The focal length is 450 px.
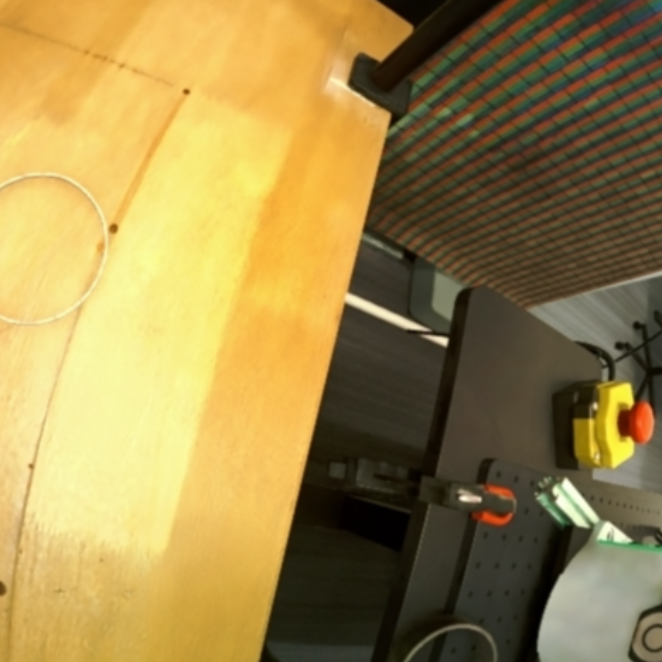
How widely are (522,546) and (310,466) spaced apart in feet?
2.912

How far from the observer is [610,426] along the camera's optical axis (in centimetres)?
34.9

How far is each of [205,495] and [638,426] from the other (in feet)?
1.192

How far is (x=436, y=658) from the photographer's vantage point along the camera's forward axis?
0.280 m

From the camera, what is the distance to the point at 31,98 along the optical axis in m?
0.192

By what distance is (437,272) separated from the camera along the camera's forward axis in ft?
4.370

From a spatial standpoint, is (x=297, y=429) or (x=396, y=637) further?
(x=396, y=637)

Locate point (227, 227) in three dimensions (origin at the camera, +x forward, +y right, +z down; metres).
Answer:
(0.245, -0.059, -0.059)

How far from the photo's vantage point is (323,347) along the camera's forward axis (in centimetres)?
26.5

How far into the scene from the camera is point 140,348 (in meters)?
0.212

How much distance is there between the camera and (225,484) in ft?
0.733

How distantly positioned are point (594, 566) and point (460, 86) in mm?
755

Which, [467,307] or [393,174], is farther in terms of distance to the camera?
[393,174]

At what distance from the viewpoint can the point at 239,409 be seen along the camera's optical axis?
234 millimetres

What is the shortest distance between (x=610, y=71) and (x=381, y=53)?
508 mm

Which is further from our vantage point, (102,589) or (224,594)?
(224,594)

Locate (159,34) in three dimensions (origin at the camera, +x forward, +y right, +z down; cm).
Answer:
(23.6, -11.6, -19.5)

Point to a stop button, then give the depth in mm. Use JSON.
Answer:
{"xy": [582, 434], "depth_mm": 361}
